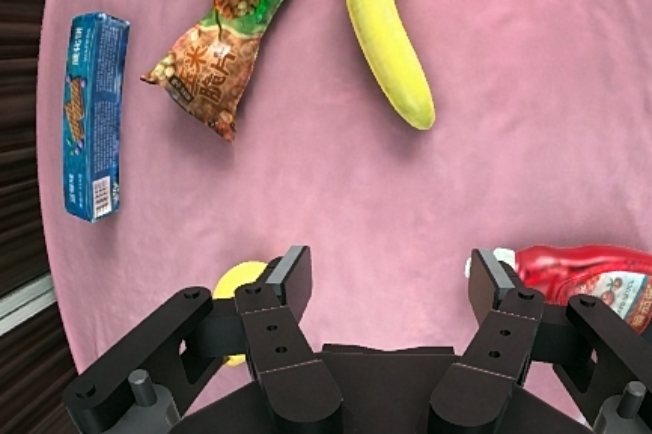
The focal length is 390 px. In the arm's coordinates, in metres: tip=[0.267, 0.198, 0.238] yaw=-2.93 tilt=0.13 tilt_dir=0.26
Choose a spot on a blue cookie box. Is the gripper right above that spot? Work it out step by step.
Blue cookie box: pixel (92, 95)
Going straight down, the gripper lands at: (418, 184)
Offset right in the image ≈ -0.305 m
Offset up in the image ≈ 0.088 m
Image right, in the arm's axes = (cos(yaw), sin(yaw)) = (cos(-2.93), sin(-2.93)) = (-0.978, -0.210)
Image up, in the arm's axes = (-sin(yaw), cos(yaw)) = (0.210, -0.978)
Move = offset right × image right + offset up × image up = -0.305 × (-0.978, -0.210) + 0.088 × (0.210, -0.978) = (0.317, -0.022) m
Goal = tip + move = (0.267, 0.198) + (0.317, -0.022) = (0.584, 0.176) m
Distance to move = √(0.317² + (-0.022)²) = 0.318 m
Lined up (within 0.02 m)? 0.318 ≥ 0.02, so no
